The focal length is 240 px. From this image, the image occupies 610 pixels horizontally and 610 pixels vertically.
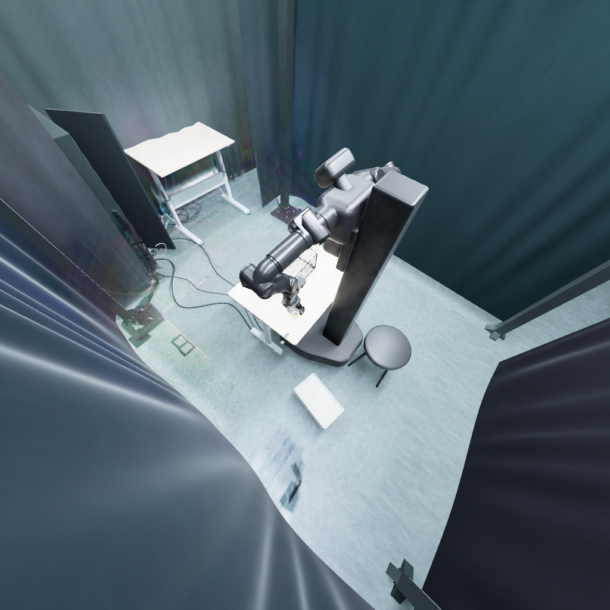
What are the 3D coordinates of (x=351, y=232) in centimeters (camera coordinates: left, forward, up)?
(-19.7, 102.3, 30.5)

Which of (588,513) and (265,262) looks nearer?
(265,262)

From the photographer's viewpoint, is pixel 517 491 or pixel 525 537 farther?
pixel 517 491

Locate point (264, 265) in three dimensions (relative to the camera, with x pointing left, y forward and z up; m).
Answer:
(0.141, 0.852, 0.137)

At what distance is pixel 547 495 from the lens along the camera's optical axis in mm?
1189

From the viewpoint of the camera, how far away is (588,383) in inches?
51.99

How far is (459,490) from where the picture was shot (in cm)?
169.5

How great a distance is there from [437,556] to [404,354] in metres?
1.237

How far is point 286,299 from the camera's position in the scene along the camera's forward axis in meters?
1.210

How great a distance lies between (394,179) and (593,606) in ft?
5.340

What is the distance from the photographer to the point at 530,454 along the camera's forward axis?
137.2 cm

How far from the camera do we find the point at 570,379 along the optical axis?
1424mm

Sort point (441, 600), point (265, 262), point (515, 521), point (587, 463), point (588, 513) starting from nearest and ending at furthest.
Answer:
point (265, 262) → point (588, 513) → point (587, 463) → point (515, 521) → point (441, 600)

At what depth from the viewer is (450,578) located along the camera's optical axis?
1349mm

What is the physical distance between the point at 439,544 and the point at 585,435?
1.107 m

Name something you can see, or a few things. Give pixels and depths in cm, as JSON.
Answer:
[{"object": "white rectangular box", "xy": [322, 404], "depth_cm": 177.9}]

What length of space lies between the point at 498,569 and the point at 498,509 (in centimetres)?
27.9

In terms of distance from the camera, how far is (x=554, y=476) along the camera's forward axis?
46.36 inches
